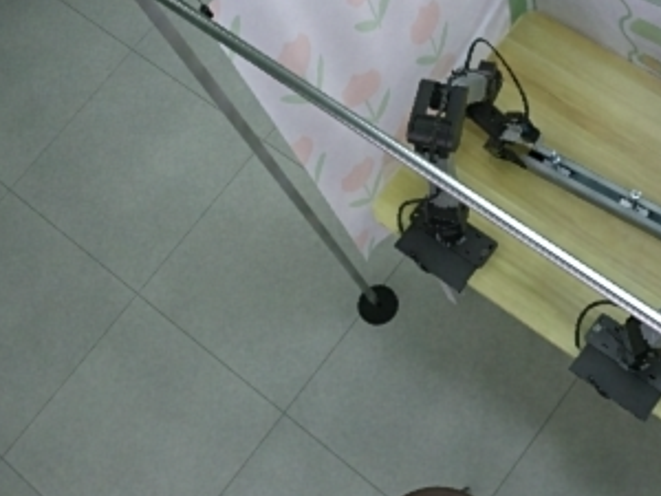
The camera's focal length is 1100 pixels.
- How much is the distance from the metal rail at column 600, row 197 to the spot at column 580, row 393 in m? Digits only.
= 0.83
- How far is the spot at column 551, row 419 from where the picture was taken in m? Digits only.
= 2.92
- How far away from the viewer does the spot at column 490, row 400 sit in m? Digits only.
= 2.98
